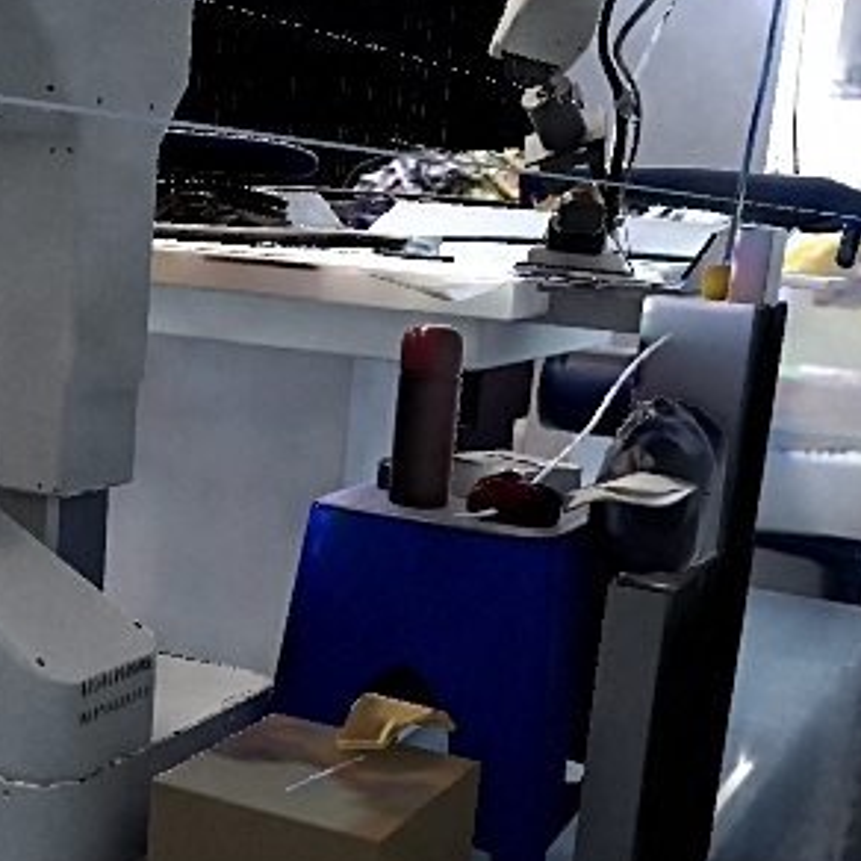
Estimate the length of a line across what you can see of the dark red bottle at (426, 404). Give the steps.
Physical size ≈ 20.6 cm
Edge pixels: (416, 510), (435, 324)
Size in pixels = √((435 − 416)² + (510 − 324)²) = 187 px
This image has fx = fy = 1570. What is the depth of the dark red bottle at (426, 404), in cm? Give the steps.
Depth = focal length × physical size / size in pixels = 1570 × 20.6 / 187 = 173.0 cm
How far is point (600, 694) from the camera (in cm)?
169.9
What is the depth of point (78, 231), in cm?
169.2
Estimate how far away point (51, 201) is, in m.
1.700
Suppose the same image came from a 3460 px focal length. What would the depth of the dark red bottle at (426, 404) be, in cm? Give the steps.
Depth = focal length × physical size / size in pixels = 3460 × 20.6 / 187 = 381.2 cm
